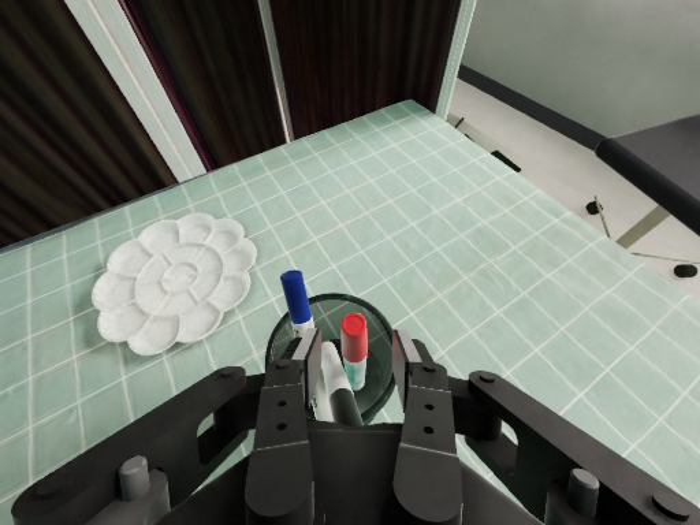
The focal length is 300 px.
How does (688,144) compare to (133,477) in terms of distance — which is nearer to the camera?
(133,477)

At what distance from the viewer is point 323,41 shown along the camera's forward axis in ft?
2.15

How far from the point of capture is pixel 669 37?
1166 millimetres

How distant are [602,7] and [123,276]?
6.543ft

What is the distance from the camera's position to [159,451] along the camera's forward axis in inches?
2.94

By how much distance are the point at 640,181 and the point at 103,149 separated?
1249 mm

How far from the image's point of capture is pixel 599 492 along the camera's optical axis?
6.3 cm

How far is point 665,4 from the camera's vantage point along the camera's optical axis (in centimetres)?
113.5

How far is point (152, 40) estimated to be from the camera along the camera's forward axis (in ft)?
1.42

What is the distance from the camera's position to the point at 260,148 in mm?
810

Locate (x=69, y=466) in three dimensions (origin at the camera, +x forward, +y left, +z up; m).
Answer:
(0.066, 0.062, -0.045)

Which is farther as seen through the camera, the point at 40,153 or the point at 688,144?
the point at 688,144

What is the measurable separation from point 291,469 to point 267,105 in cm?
91.2

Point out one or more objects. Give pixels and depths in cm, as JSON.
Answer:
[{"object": "white marker", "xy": [330, 354], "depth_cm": 24.3}, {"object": "white flower-shaped paint palette", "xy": [156, 279], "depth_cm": 34.1}]

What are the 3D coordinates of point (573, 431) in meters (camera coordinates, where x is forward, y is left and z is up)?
(0.077, -0.058, -0.044)

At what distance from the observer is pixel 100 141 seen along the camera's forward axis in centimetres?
48.7

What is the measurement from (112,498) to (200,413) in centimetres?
2.4

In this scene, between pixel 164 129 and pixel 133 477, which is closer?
pixel 133 477
